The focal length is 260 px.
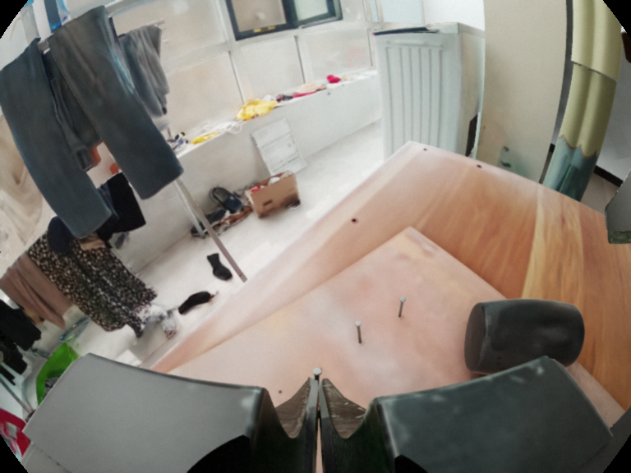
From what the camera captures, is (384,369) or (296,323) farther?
(296,323)

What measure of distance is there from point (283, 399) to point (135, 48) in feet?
4.270

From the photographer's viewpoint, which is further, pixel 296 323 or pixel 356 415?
pixel 296 323

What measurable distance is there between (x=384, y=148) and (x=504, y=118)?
726 millimetres

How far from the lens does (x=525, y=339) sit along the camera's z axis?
0.341ft

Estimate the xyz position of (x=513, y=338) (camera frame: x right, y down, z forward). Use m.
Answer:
(0.113, 0.058, 0.107)

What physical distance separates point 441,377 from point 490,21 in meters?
1.461

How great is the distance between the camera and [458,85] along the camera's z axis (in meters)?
0.874

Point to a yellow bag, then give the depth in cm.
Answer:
(255, 105), 161.3 cm

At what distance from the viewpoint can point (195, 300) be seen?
1.118 metres

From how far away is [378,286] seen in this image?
0.692 ft

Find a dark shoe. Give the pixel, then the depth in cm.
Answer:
[230,199], 153.5 cm

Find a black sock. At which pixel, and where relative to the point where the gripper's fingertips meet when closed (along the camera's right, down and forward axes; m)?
(214, 263), offset (-0.540, 0.076, 1.189)

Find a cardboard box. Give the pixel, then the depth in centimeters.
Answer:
[282,190], 149.1 centimeters

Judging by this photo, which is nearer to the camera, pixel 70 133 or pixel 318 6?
pixel 70 133

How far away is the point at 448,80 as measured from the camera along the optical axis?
889 mm

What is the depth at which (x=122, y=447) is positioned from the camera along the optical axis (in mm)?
9

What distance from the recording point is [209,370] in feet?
0.579

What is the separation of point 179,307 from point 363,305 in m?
1.194

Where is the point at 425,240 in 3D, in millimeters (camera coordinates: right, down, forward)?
(108, 4, 237)

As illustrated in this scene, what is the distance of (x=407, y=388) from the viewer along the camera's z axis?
146 mm
